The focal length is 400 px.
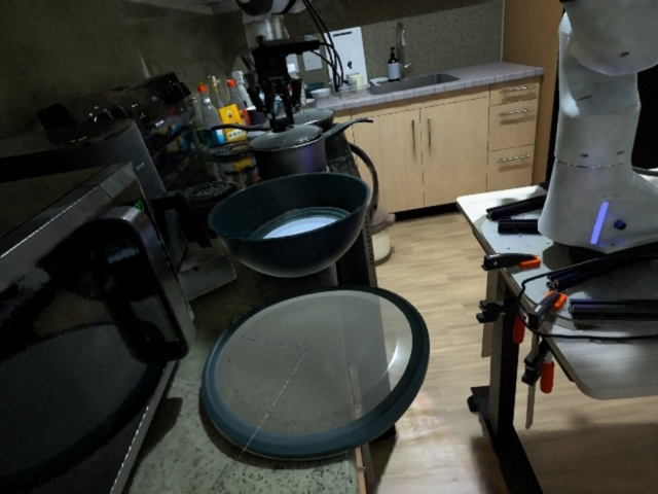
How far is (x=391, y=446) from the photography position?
4.380ft

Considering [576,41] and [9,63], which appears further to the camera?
[9,63]

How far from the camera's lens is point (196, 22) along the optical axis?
2.188m

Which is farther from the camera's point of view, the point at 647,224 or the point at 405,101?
the point at 405,101

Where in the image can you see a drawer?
(520, 94)

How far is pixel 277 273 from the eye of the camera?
67.4 centimetres

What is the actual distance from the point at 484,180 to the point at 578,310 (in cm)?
213.5

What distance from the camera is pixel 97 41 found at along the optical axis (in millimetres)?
1169

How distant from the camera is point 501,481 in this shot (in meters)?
1.183

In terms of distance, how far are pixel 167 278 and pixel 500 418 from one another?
43.56 inches

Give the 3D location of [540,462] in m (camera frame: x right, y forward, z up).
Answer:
(0.643, 1.211, -0.656)

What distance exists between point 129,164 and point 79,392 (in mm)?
282

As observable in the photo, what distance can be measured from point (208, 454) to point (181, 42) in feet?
6.449

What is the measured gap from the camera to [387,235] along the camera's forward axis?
7.564 feet

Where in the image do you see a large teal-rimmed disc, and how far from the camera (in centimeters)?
[363, 365], 48.2 centimeters

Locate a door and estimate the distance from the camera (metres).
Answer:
(447, 181), 2.573 metres

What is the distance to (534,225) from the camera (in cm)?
85.1

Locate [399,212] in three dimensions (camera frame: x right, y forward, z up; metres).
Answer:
(0.488, 2.755, 0.239)

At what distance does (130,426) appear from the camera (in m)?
0.409

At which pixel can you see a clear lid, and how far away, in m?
[283,141], 0.920 m

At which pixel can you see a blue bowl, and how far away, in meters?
[229, 220], 0.782 meters

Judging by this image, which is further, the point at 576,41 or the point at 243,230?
the point at 243,230
